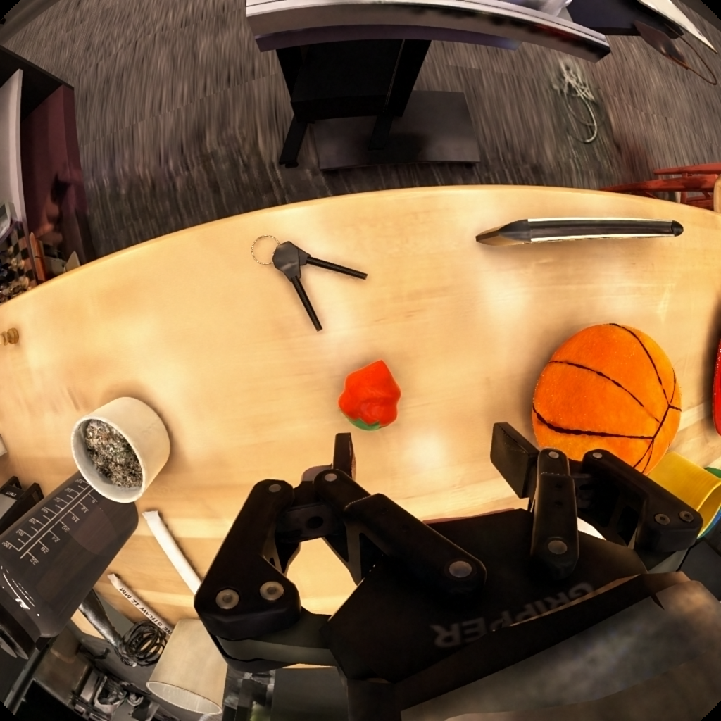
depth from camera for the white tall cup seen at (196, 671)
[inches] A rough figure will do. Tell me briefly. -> 10 inches, roughly.
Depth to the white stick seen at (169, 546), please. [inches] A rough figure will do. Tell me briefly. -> Roughly 11 inches from the viewpoint.
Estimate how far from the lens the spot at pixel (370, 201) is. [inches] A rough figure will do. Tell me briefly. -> 9 inches.
